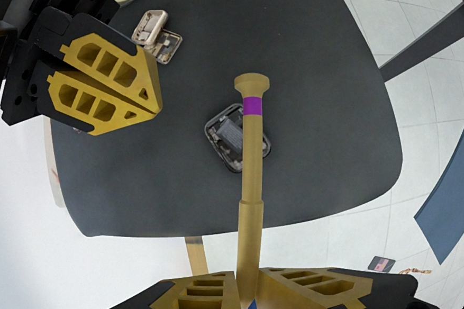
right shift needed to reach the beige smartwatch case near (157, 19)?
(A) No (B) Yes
A
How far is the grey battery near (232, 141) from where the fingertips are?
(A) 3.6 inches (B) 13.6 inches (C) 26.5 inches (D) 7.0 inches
A
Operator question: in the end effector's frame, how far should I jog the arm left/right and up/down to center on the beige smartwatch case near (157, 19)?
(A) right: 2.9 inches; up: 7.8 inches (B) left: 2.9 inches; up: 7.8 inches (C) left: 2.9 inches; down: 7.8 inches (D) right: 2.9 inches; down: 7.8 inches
B
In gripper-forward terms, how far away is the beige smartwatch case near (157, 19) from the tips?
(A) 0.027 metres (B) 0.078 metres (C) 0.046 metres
B
